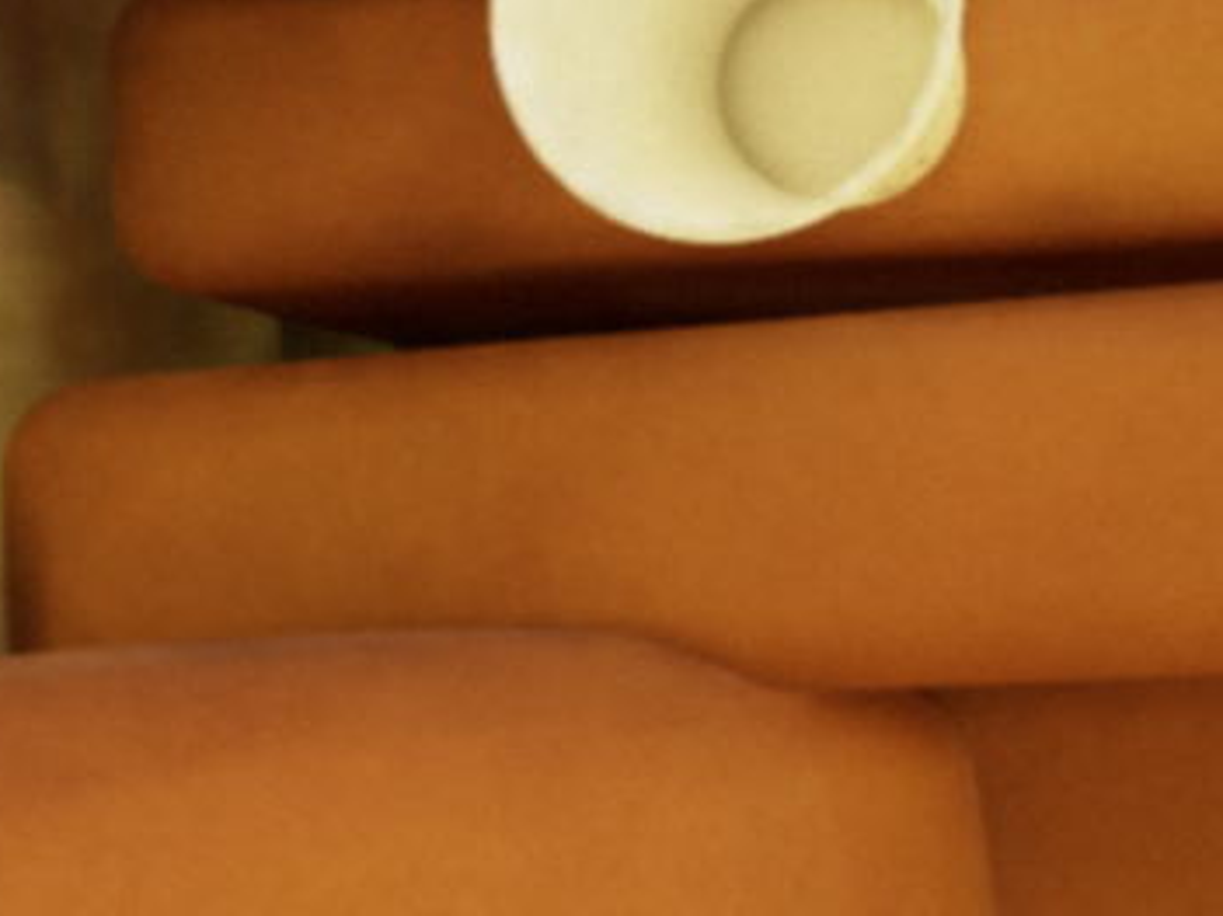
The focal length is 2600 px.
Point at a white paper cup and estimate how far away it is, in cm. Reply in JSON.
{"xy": [817, 15], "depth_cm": 58.3}
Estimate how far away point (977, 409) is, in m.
0.559
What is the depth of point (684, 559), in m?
0.575
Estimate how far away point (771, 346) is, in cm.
58.3
